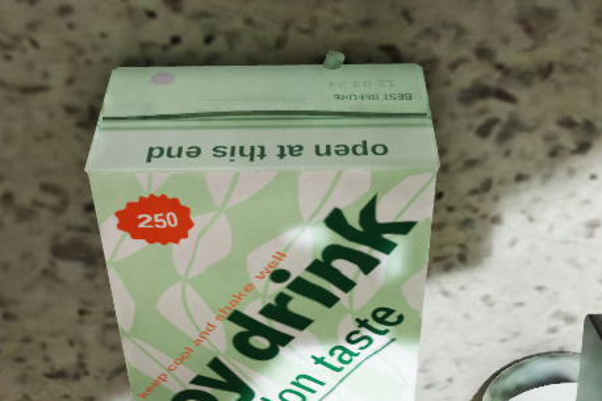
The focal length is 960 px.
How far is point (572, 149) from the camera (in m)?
0.223
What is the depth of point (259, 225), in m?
0.188
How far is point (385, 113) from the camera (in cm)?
19.1
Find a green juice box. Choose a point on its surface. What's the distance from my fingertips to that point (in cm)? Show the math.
Where the fingertips would meet: pixel (280, 330), depth ≈ 14.9 cm
Green juice box: pixel (224, 267), depth ≈ 19.5 cm
Ahead = object depth - fingertip depth = 19.5 - 14.9 = 4.6 cm
Right of the fingertips ≈ -1.3 cm
Down from the fingertips ≈ -0.7 cm
Distance = √(ahead² + right² + down²) = √(4.6² + (-1.3)² + (-0.7)²) = 4.8 cm
